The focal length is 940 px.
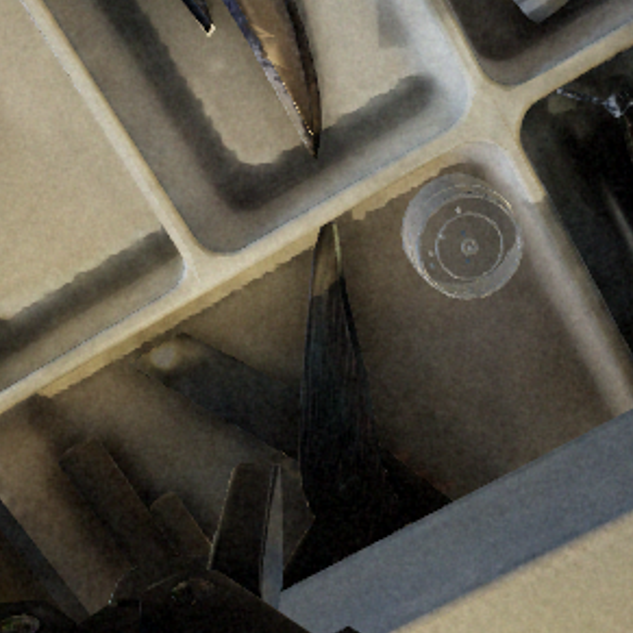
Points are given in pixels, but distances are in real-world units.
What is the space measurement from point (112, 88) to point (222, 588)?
188 mm

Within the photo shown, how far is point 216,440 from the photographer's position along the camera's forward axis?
1.074 ft

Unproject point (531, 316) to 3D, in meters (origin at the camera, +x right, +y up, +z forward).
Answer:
(0.072, 0.000, 0.312)

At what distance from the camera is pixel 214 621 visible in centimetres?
10.1

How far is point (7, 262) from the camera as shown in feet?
1.029

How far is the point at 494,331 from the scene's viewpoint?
1.029 ft

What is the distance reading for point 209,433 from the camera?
1.072 ft

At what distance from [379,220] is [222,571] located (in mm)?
202

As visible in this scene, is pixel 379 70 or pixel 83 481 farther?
pixel 83 481

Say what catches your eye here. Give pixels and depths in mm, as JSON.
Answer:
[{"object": "clear cup", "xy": [479, 253], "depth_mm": 279}]

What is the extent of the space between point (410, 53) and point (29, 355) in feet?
0.497

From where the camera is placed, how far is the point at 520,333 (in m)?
0.313

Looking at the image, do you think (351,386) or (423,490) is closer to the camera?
(351,386)

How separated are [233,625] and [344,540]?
0.214 meters

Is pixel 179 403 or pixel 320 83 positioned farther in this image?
pixel 179 403

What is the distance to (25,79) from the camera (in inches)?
11.76

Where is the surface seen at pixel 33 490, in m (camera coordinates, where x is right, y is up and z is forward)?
(-0.092, -0.057, 0.308)

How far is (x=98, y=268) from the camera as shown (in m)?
0.313
